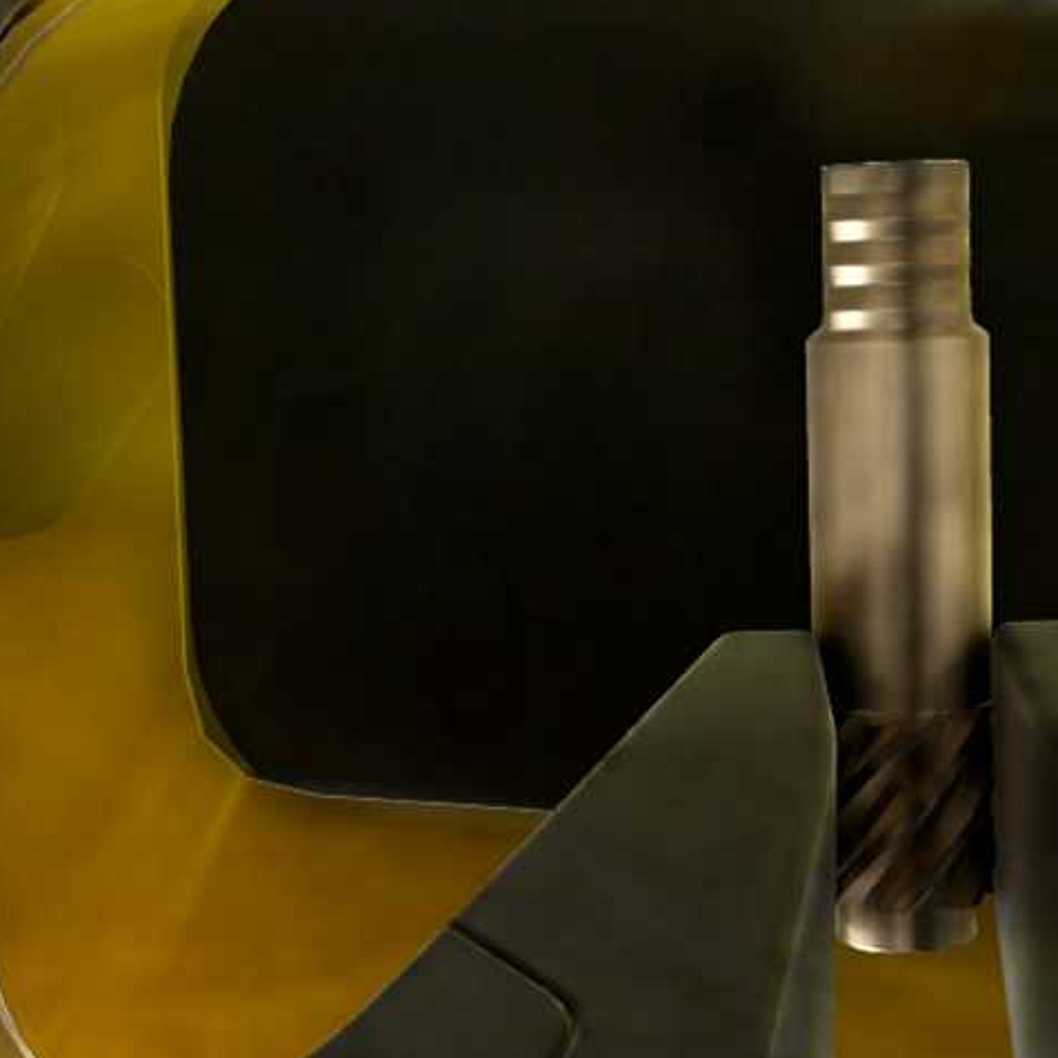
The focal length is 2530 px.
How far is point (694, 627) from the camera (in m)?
0.168
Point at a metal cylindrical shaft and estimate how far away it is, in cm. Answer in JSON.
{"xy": [887, 294], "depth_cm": 10.3}
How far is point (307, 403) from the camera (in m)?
0.162
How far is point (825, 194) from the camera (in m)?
0.104
